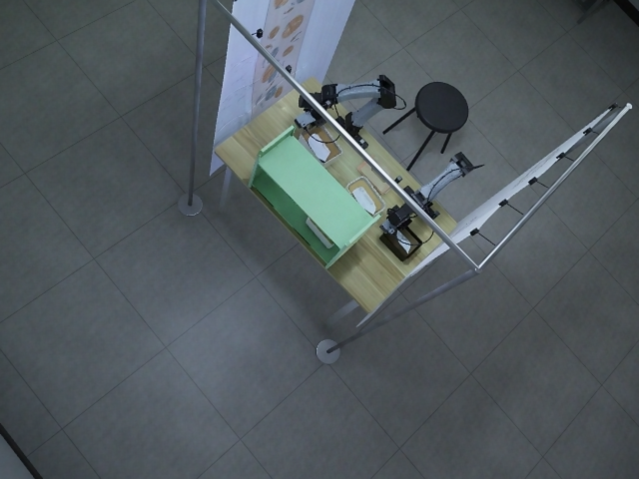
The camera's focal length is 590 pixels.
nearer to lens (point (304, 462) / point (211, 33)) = point (304, 462)
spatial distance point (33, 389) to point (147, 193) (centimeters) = 115
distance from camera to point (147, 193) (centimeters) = 326
